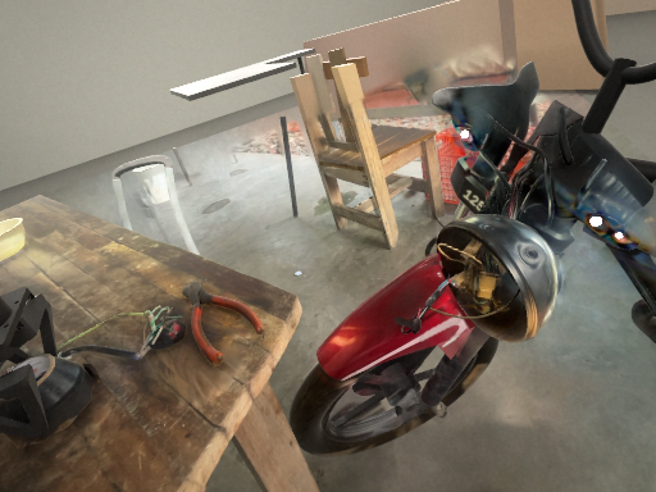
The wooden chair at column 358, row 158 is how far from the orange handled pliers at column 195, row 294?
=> 62.4 inches
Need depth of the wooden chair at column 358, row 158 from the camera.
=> 77.5 inches
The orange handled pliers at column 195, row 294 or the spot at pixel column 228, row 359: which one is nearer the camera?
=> the spot at pixel column 228, row 359
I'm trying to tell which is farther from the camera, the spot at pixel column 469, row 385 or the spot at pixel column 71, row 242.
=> the spot at pixel column 469, row 385
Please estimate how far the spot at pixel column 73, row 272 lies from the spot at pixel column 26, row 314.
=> 15.0 inches
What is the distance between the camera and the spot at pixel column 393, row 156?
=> 75.8 inches
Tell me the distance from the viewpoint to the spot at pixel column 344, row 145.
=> 81.5 inches
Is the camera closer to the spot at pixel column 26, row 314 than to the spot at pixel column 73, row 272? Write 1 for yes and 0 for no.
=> 1
